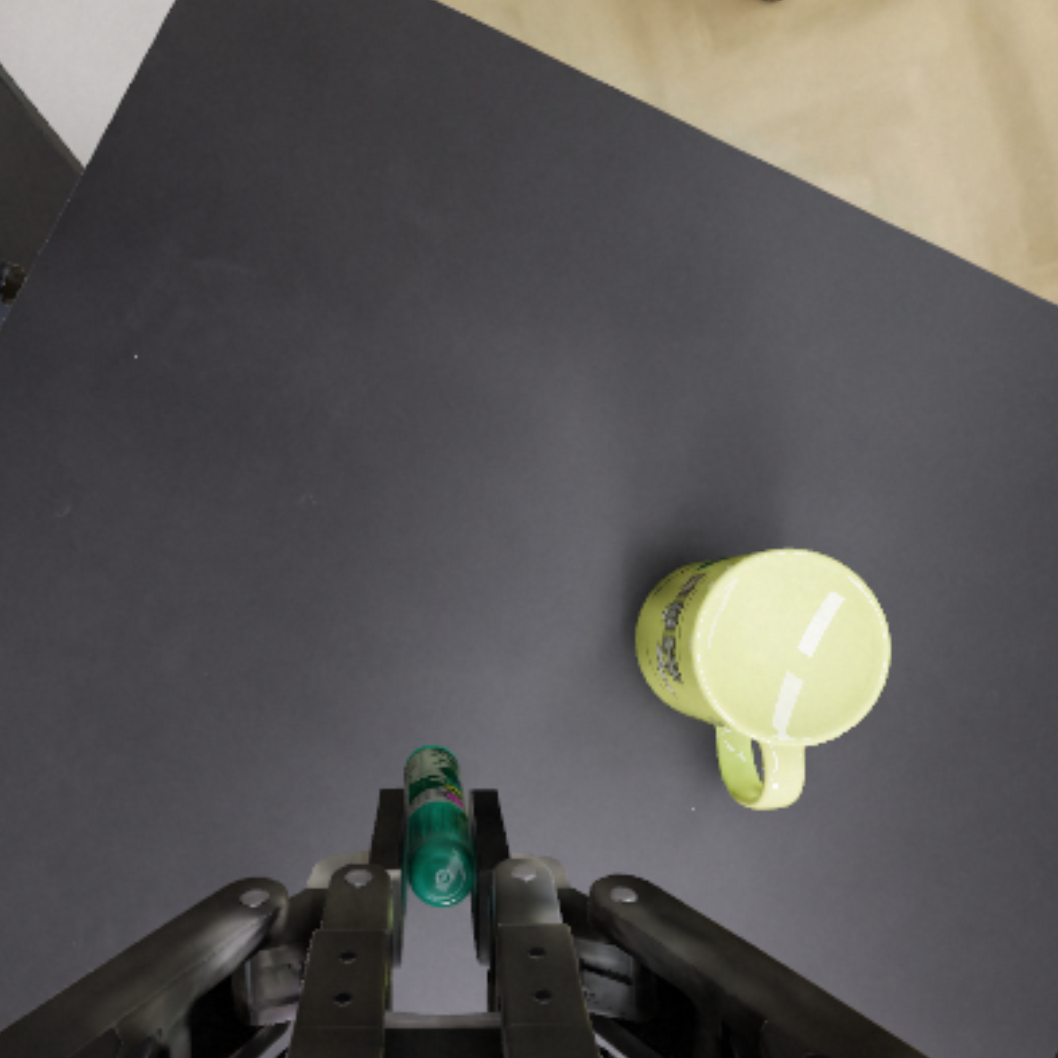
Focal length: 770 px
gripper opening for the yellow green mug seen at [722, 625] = 9.3 centimetres.
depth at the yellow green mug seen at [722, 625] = 32.9 centimetres.
